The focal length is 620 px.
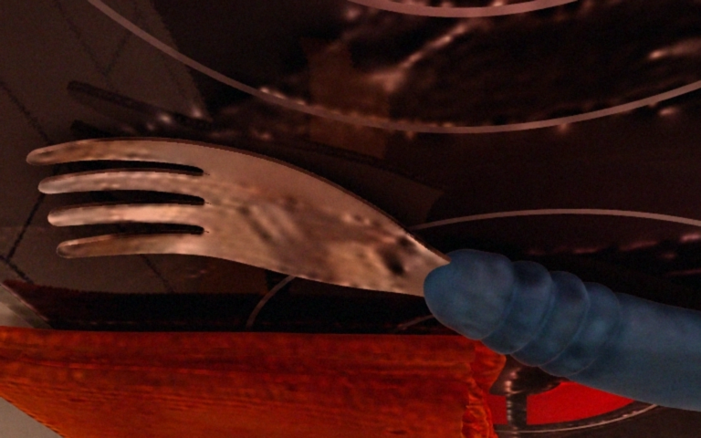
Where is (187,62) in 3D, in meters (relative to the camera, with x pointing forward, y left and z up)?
(0.063, 0.017, 0.016)

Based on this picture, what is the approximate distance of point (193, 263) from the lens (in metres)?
0.10

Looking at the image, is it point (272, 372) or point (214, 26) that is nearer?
point (214, 26)

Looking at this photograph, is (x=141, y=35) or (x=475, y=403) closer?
(x=141, y=35)

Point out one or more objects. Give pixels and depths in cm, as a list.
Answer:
- fork [379,255]: 8.1 cm

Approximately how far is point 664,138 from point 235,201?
2.01 inches

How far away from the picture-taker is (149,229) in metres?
0.09

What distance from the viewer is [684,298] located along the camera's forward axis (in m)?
0.09

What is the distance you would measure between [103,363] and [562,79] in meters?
0.10

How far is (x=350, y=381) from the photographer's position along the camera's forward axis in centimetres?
10.8

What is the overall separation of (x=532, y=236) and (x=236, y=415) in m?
0.07

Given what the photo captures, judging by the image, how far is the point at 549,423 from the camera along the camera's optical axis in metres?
0.14

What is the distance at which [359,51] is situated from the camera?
6.1 centimetres

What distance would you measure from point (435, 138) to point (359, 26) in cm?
1.7

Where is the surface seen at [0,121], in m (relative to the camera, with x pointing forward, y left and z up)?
(0.073, 0.041, 0.012)

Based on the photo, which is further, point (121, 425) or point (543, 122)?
point (121, 425)

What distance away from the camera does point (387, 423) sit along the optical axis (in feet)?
0.36

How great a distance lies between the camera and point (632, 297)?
0.07m
